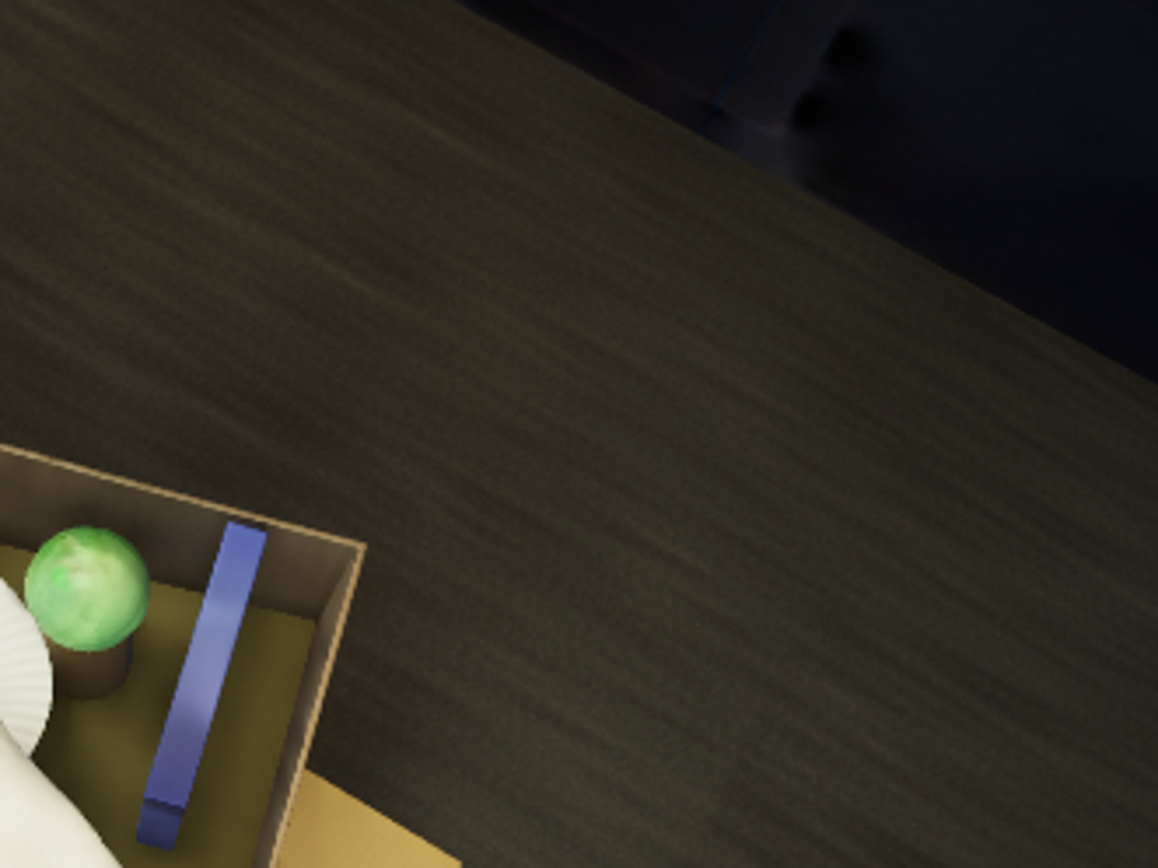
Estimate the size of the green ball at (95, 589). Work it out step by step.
Real size ≈ 7.7 cm
Opposite edges: (24, 589), (149, 589)
Size in pixels = 149 - 24 = 125 px
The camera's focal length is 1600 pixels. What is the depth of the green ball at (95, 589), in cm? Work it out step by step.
Distance = focal length · real size / size in pixels = 1600 · 7.7 / 125 = 98.6 cm
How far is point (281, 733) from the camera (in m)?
1.149
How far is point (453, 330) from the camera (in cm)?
225.7
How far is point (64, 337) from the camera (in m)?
2.159
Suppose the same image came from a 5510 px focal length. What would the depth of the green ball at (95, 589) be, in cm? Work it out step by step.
Distance = focal length · real size / size in pixels = 5510 · 7.7 / 125 = 339.4 cm
